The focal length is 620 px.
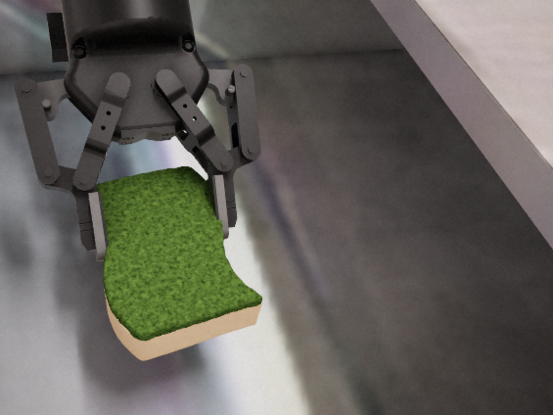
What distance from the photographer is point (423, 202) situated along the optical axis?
51.0 centimetres

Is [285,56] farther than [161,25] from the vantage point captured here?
Yes

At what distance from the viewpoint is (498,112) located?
0.792 ft

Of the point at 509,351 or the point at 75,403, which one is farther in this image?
the point at 509,351

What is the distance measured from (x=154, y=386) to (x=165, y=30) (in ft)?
0.679

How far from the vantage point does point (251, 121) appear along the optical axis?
1.226ft

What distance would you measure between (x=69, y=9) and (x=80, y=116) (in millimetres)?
187

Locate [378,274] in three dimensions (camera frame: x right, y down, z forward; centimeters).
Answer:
(7.4, 4.9, 45.1)

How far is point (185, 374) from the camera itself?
1.236 feet

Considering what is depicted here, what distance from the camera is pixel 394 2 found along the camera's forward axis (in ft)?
1.003

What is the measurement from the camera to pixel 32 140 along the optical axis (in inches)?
13.10

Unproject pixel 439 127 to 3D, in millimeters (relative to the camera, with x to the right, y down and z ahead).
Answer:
(154, -75, 582)

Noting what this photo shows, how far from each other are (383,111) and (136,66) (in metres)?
0.294

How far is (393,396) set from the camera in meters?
0.387

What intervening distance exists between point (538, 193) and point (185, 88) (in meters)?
0.214

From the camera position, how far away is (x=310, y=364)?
394 mm

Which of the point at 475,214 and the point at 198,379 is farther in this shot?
the point at 475,214
